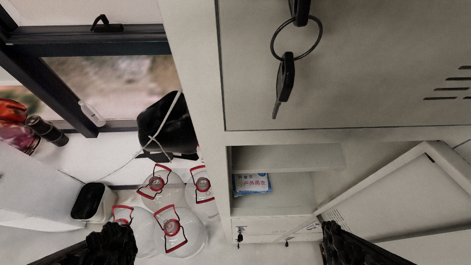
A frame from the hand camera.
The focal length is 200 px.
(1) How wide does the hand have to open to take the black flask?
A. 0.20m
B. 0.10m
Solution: B.
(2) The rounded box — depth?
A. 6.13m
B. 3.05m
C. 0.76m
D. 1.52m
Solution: D.
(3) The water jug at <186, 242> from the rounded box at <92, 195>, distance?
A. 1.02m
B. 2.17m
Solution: A.
